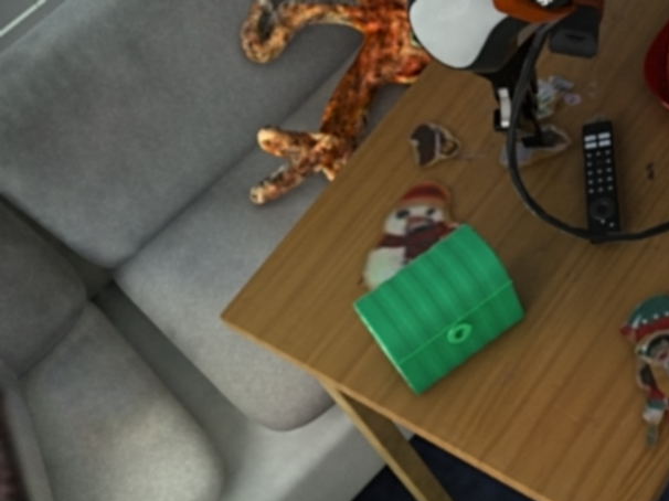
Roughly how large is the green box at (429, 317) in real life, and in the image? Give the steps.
Real span ≈ 12.8 cm
Opposite edges: (384, 350), (502, 264)
Apparent span = sqrt((502 - 384)^2 + (350 - 264)^2) = 146 px
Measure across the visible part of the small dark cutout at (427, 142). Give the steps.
Real span ≈ 4.6 cm
Opposite edges: (413, 147), (451, 135)
Apparent span = sqrt((451 - 413)^2 + (147 - 135)^2) = 40 px
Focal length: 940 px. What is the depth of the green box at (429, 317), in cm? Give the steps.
Depth = focal length * real span / apparent span = 940 * 12.8 / 146 = 82.4 cm
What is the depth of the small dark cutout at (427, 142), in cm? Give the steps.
Depth = focal length * real span / apparent span = 940 * 4.6 / 40 = 108.1 cm
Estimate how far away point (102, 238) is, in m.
1.78
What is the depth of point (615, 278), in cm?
88.3
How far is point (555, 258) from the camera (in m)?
0.92
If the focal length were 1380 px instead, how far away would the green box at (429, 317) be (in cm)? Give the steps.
Depth = focal length * real span / apparent span = 1380 * 12.8 / 146 = 121.0 cm
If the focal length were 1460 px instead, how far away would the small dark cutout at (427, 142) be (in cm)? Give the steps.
Depth = focal length * real span / apparent span = 1460 * 4.6 / 40 = 167.9 cm
